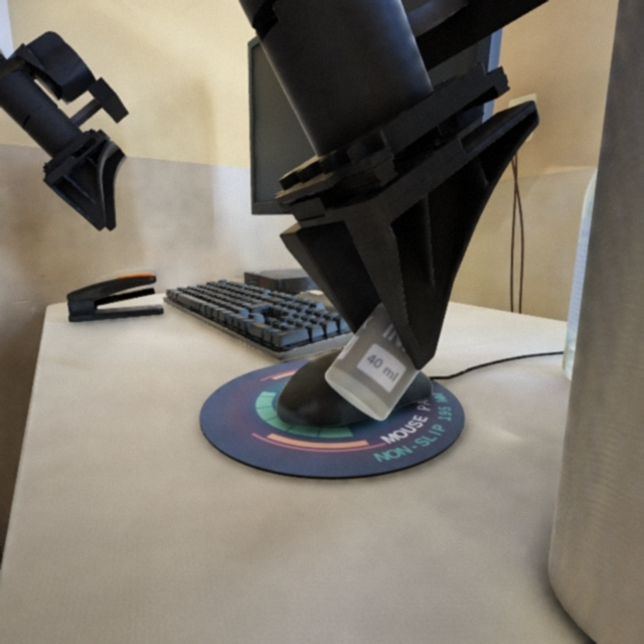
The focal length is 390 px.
Looking through the camera, the black keyboard at (253, 321) is about 469 millimetres away.
The spot at pixel (211, 557) appears at a camera distance of 161 millimetres.
The spot at pixel (611, 147) lies at roughly 108 millimetres from the camera.
The spot at pixel (619, 589) and the black keyboard at (253, 321) are 400 millimetres apart.
Comparing how far the small bottle at (376, 390) and the spot at pixel (167, 470) are from the camera, the nearer is the small bottle at (376, 390).
Of the spot at pixel (576, 489) and the spot at pixel (423, 482), nearest the camera position is the spot at pixel (576, 489).
The z-distance from the camera to the spot at pixel (57, 327) is 562 millimetres.
